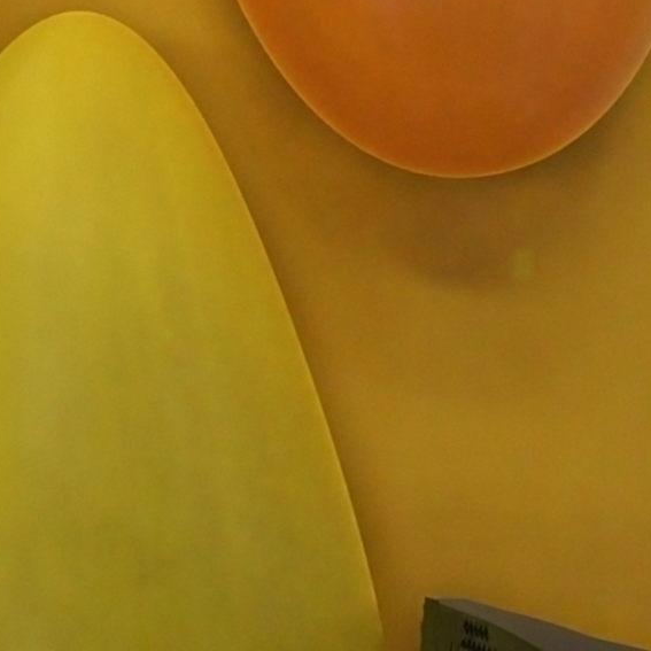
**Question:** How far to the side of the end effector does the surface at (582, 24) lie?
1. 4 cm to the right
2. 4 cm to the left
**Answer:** 1

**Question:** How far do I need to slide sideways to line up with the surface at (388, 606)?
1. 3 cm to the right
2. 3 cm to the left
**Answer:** 1

